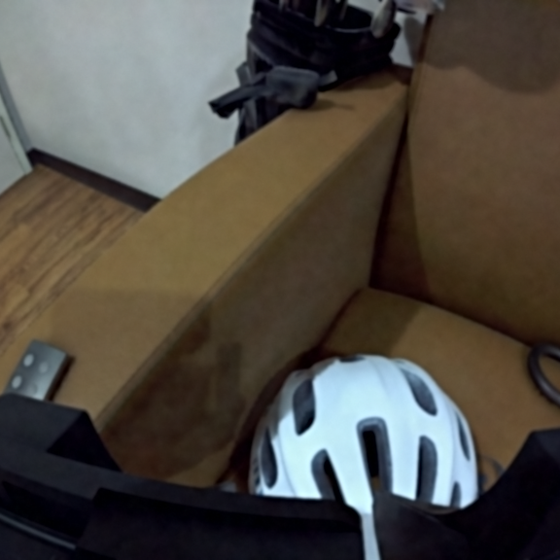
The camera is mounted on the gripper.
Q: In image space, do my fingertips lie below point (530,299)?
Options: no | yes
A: yes
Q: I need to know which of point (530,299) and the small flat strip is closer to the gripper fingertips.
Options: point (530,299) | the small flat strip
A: the small flat strip
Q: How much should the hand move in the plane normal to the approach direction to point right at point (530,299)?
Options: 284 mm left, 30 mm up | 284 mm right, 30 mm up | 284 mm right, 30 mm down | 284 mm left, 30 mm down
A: 284 mm right, 30 mm down
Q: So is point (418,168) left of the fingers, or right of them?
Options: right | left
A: right
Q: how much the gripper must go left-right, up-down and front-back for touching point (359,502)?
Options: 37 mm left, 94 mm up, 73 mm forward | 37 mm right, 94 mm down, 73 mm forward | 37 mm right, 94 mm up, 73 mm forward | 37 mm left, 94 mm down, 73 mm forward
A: 37 mm right, 94 mm down, 73 mm forward
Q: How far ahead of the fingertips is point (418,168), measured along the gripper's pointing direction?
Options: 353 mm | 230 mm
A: 353 mm
